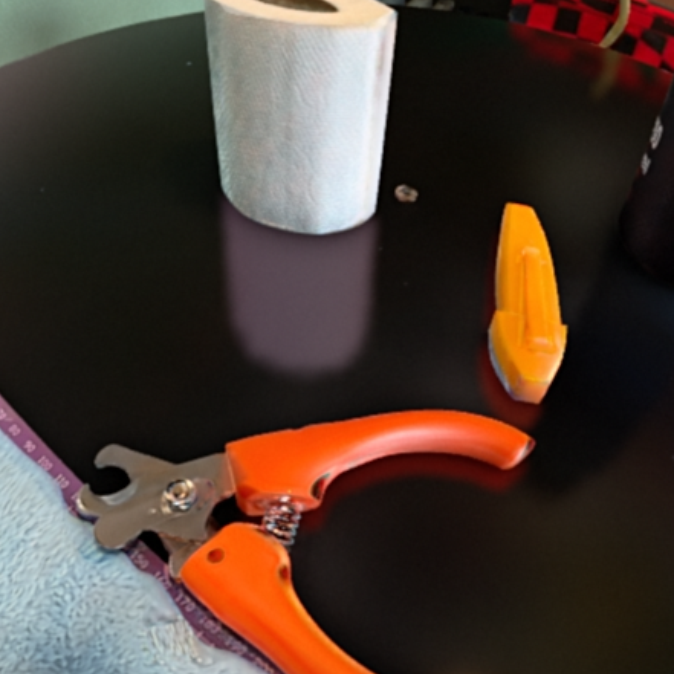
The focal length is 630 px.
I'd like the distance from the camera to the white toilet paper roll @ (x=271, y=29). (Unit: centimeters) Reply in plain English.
The white toilet paper roll @ (x=271, y=29) sits 21.2 centimeters from the camera.
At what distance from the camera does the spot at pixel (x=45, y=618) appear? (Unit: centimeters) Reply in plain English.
From the lens, the spot at pixel (x=45, y=618) is about 15.8 centimeters away.
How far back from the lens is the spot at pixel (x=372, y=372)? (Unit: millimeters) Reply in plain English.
From the lens, the spot at pixel (x=372, y=372) is about 235 millimeters away.
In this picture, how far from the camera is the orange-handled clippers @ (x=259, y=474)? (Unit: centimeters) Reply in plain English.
The camera sees the orange-handled clippers @ (x=259, y=474) at a depth of 18.9 centimeters.
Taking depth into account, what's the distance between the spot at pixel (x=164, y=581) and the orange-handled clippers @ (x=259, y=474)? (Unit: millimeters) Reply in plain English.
The distance from the spot at pixel (x=164, y=581) to the orange-handled clippers @ (x=259, y=474) is 44 millimeters.
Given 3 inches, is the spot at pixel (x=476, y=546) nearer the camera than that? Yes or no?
no
